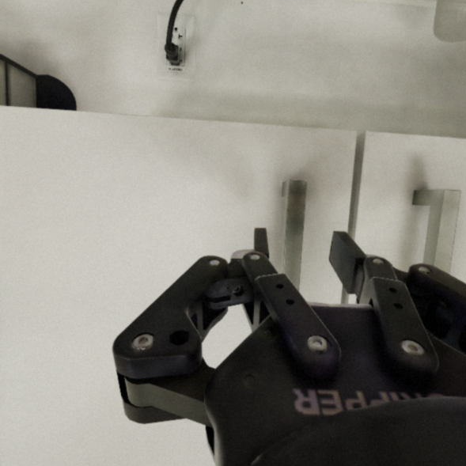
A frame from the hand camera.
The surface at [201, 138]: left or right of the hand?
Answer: left
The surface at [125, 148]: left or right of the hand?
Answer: left
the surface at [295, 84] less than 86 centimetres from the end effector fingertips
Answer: yes
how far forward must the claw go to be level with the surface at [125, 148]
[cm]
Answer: 5.2
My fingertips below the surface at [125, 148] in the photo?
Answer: yes
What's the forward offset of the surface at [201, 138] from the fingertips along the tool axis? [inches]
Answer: 2.2
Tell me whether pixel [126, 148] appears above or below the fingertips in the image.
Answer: above
